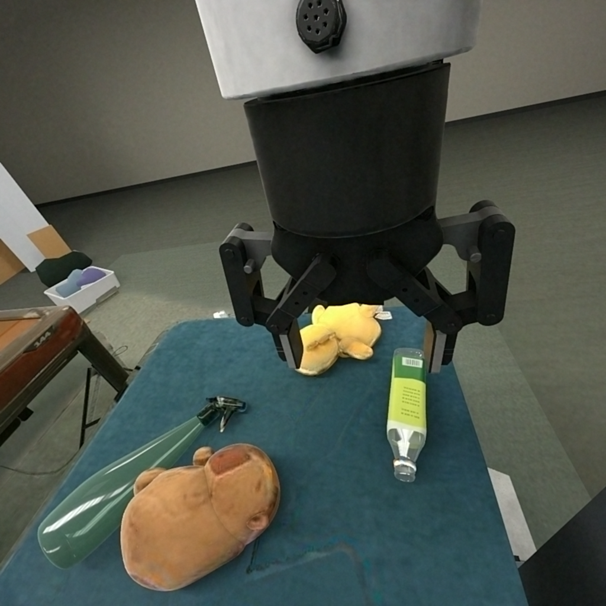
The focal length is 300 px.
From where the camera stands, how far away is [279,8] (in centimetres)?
7.0

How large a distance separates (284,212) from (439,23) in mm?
68

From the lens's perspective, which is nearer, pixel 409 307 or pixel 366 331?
pixel 409 307

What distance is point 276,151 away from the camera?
101 millimetres

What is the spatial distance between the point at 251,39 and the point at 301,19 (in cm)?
2.1

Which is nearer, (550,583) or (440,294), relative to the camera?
(440,294)

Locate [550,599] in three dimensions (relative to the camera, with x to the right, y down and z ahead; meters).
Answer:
(0.443, 0.530, 0.529)

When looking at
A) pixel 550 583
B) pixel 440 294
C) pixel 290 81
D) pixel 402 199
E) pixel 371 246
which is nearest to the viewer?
pixel 290 81

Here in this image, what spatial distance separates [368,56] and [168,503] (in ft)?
1.513

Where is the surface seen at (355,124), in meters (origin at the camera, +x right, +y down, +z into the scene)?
(0.016, -0.052, 0.087)

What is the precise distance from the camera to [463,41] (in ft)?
0.262

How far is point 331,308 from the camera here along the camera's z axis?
618mm

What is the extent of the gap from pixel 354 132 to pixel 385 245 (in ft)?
0.196

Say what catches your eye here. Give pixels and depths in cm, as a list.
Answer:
- green spray bottle [104, 511]: 40.9 cm
- clear bottle [409, 418]: 42.9 cm
- brown capybara plush [229, 499]: 36.4 cm

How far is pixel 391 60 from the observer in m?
0.074

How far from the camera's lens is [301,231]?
0.382ft

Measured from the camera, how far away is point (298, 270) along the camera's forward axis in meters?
0.155

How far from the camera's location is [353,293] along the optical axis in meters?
0.158
